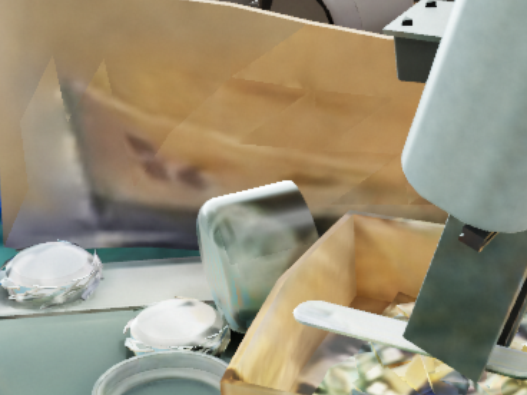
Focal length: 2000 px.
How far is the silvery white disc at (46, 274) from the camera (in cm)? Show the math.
Real size ≈ 4.5 cm
Endpoints: (0, 284), (101, 264)
Size in pixels = √((101 - 0)² + (284 - 264)²) = 103 px
Distance = focal length · real size / size in pixels = 2000 · 4.5 / 103 = 87.4 cm
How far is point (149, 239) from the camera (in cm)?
95.7
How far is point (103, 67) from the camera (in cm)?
88.4
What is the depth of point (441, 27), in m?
0.62
